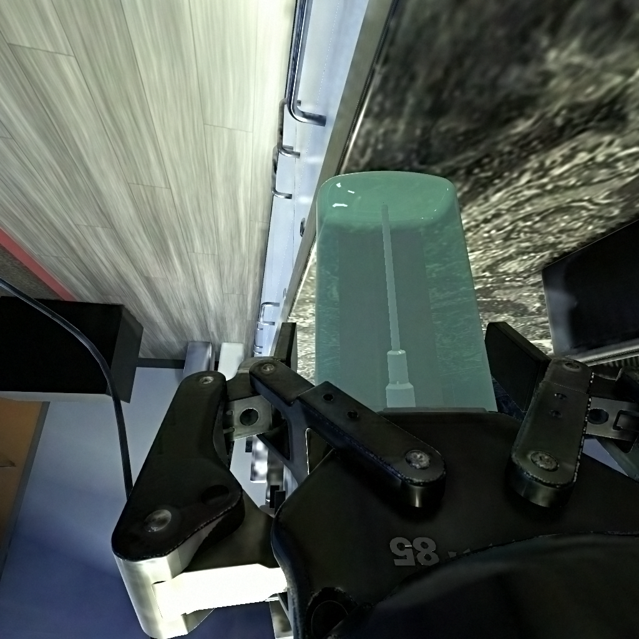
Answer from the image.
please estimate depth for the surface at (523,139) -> ~6.2 in
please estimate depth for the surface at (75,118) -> ~41.3 in
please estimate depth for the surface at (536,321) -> ~14.6 in
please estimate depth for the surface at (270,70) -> ~36.2 in
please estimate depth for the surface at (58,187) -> ~51.9 in
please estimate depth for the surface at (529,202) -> ~7.7 in
